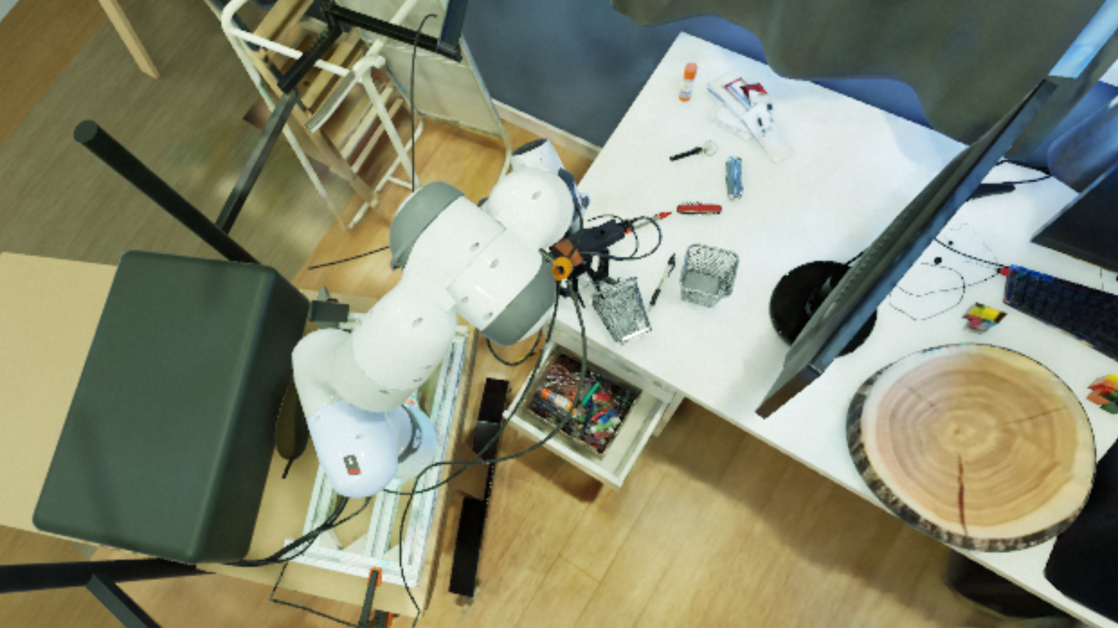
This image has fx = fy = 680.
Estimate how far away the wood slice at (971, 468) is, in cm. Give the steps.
Actual span ≈ 36.3 cm
Edge pixels: (971, 342), (971, 550)
Span in pixels = 550 − 342 = 208 px
Distance = focal length × actual span ÷ span in pixels = 680 × 36.3 ÷ 208 = 118.7 cm
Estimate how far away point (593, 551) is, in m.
1.971
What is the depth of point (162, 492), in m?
1.197
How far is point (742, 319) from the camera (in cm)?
136.4
